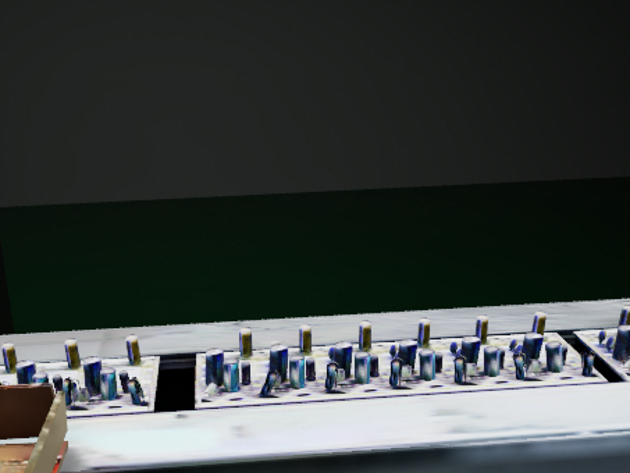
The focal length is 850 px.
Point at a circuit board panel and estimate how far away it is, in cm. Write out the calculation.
Location: (328, 373)
Endpoints: (196, 370), (570, 345)
Size in pixels = √((570 - 196)² + (370 - 345)²) = 375 px
Real size ≈ 19.9 cm
Distance = focal length × real size / size in pixels = 850 × 19.9 / 375 = 45.1 cm
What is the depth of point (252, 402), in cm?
43.6
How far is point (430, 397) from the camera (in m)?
0.433
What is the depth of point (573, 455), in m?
0.393
